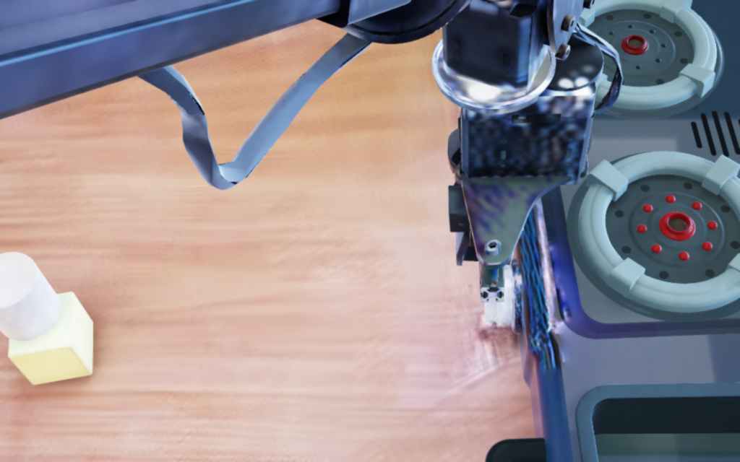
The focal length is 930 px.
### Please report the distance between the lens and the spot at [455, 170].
Its depth is about 34.4 centimetres.

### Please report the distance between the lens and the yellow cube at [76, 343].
Its depth is about 42.3 centimetres.

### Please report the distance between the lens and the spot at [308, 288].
Its depth is about 46.0 centimetres.

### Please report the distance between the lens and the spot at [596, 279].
Its depth is about 40.2 centimetres.

